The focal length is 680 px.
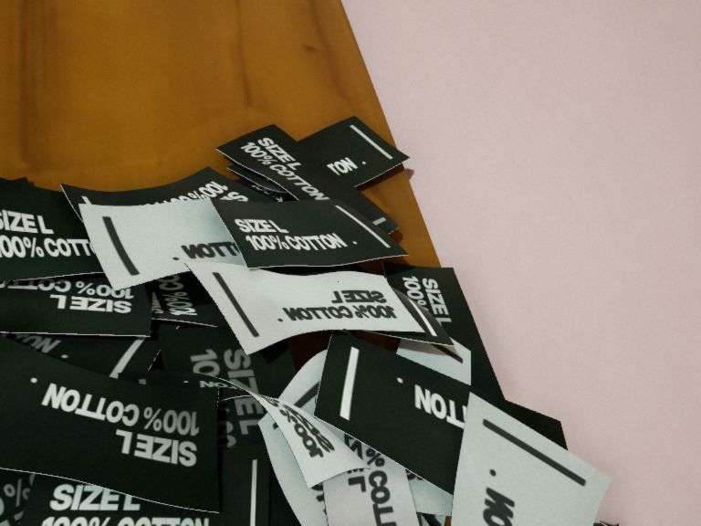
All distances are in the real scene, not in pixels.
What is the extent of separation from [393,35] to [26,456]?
0.347 meters

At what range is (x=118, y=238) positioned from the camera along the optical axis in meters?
0.246

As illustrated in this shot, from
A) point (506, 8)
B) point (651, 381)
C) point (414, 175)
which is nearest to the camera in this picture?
point (651, 381)

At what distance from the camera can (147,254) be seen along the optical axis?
0.805 feet

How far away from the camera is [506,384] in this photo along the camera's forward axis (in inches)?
13.07

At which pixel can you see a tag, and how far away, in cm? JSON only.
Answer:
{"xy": [292, 225], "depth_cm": 29.4}

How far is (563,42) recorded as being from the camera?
310 mm

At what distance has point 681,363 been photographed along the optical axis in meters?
0.248

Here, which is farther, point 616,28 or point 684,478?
point 616,28

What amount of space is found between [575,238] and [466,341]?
7.1 centimetres

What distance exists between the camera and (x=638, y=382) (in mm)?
264

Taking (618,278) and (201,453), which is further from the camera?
(618,278)

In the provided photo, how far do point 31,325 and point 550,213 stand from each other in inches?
8.64

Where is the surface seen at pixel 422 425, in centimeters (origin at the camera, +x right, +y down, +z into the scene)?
(2.6, 5.9, 24.6)

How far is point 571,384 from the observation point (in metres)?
0.294

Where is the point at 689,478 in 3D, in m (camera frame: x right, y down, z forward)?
(0.121, 0.077, 0.243)

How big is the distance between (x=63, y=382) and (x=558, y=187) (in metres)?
0.219

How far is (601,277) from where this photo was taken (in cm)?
28.3
